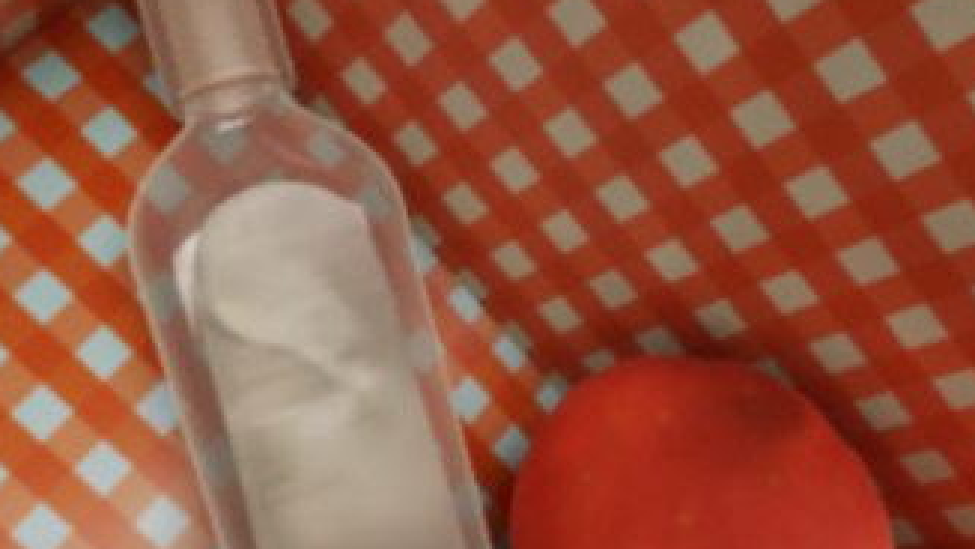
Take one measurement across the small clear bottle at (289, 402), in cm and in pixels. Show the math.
Physical span ≈ 3.4 cm
Edges: (184, 432), (443, 360)
Span in the image = √((443 − 184)² + (432 − 360)²) = 269 px
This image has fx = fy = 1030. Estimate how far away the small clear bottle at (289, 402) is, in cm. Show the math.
Distance from the camera = focal length × physical span / span in the image = 1030 × 3.4 / 269 = 13.0 cm
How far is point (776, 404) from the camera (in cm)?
12.6
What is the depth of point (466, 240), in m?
0.147
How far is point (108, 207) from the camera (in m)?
0.133
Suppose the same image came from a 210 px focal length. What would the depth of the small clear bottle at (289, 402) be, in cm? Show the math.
Distance from the camera = focal length × physical span / span in the image = 210 × 3.4 / 269 = 2.7 cm
